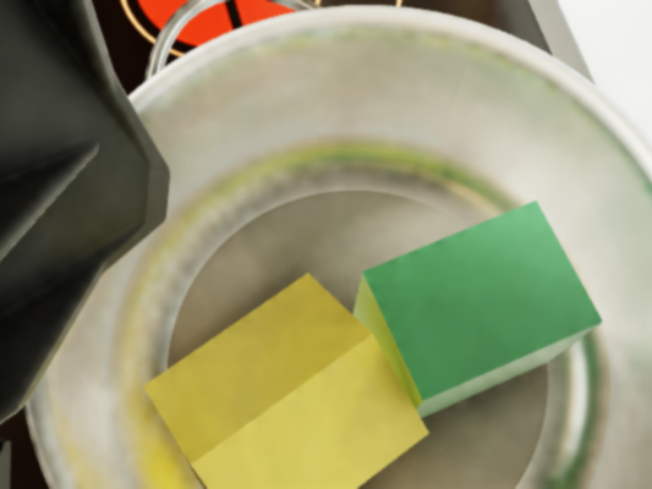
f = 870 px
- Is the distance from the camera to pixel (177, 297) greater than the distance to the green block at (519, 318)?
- Yep
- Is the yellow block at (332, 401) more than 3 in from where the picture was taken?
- Yep
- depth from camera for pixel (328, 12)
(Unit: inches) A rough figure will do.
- 7 in
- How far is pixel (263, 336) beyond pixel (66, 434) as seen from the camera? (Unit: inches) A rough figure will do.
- 1 in
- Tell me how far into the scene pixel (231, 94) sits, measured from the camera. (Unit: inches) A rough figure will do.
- 7 in
